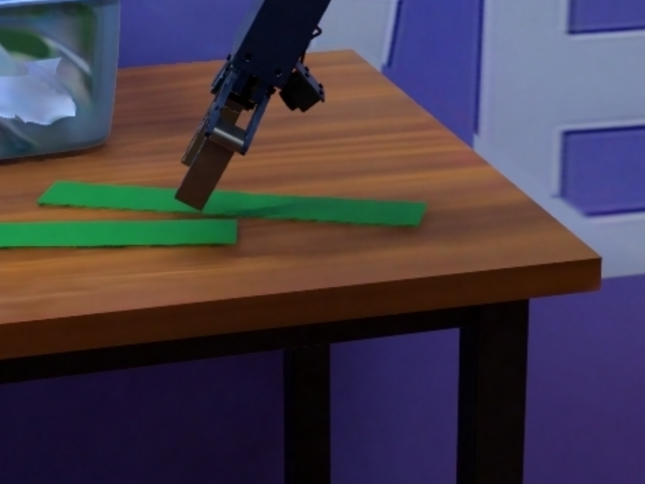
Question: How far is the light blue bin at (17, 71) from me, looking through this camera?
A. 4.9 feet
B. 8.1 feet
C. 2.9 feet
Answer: A

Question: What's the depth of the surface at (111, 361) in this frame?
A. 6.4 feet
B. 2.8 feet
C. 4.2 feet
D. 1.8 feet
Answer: C

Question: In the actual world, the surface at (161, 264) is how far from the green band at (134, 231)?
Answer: 0.2 feet

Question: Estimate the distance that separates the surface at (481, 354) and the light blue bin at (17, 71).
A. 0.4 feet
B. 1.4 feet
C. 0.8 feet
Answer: B

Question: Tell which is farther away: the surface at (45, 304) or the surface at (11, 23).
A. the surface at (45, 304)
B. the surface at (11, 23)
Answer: B

